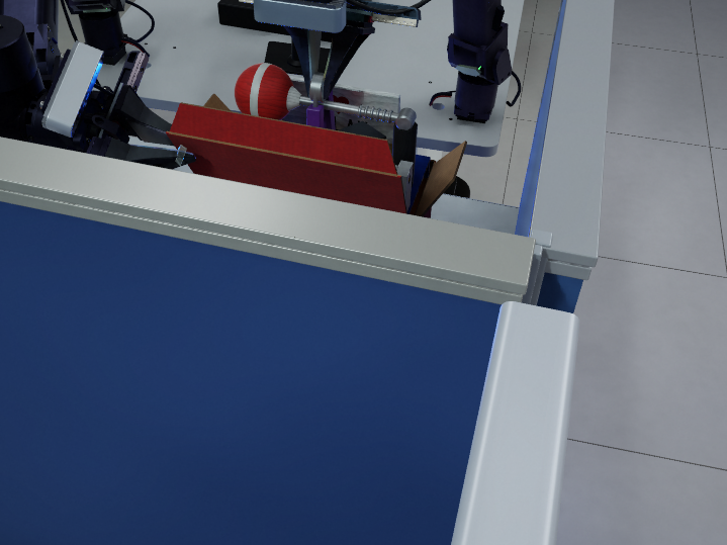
closest between point [184, 458] and point [281, 380]: Point [281, 380].
closest between point [3, 316] and point [420, 48]: Point [3, 316].
closest between point [453, 114] and point [342, 132]: Point [342, 132].
point [117, 540] observed depth: 62.6 cm.
point [453, 114] / point [3, 316] distance: 87.2 cm.
point [420, 48] → point [342, 132] length: 76.2 cm.
point [117, 540] distance from point [184, 458]: 15.7 cm.
